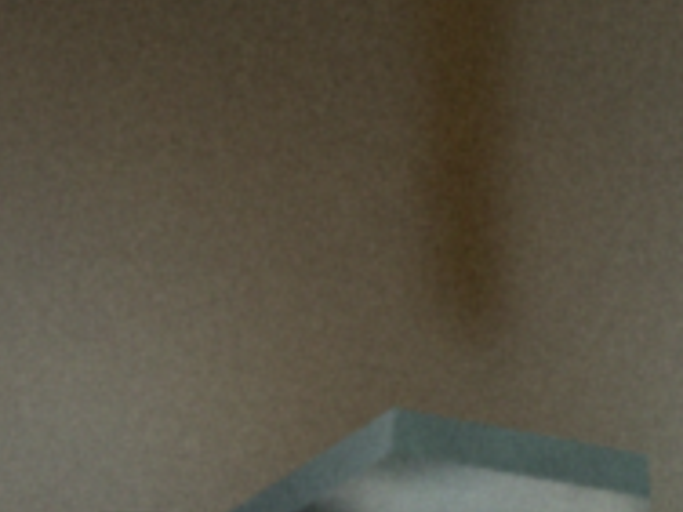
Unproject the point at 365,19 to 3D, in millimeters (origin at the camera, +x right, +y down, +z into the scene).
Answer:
(2, -19, 181)

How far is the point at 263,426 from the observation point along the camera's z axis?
0.676ft

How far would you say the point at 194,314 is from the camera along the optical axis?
7.84 inches

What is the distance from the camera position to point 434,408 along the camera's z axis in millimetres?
204

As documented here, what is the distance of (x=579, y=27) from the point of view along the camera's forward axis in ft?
0.59

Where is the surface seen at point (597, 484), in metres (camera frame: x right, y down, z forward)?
(0.013, 0.012, 0.114)

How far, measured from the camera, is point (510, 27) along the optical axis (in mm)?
180

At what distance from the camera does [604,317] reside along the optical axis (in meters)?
0.20

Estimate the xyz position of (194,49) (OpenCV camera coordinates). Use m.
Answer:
(-0.012, -0.017, 0.183)

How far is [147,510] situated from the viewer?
0.699 feet

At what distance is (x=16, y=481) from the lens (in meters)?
0.21

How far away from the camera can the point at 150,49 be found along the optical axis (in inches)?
7.23
